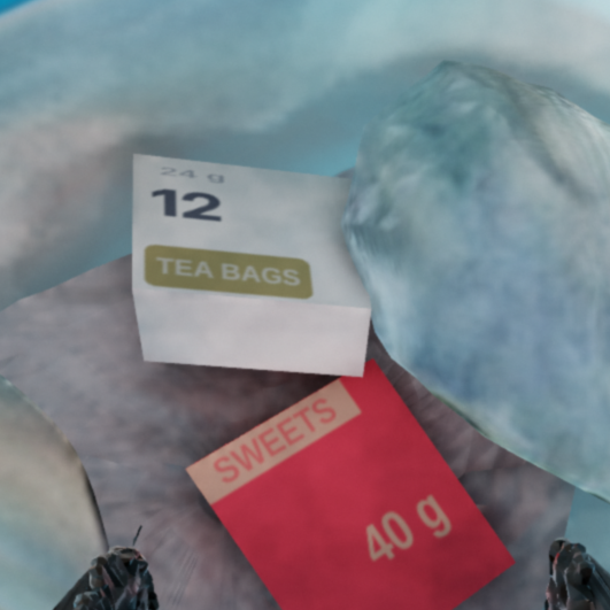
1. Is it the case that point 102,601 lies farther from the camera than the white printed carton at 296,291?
no
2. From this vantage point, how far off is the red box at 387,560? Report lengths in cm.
20.0 centimeters
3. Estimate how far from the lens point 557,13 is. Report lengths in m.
0.174 meters
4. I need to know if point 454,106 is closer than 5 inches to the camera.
no
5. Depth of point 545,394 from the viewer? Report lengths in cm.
18.4 centimeters
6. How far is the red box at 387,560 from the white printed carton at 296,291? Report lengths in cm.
6.8 centimeters
